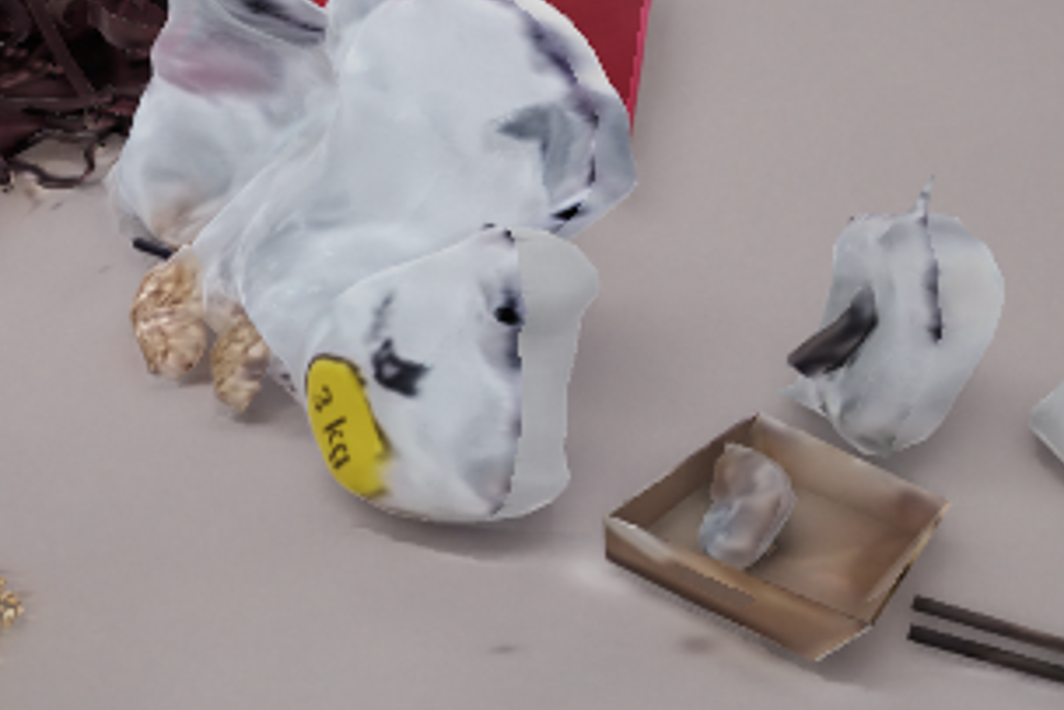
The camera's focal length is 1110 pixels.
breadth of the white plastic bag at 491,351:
7.4 in
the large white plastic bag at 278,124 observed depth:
36.9 in
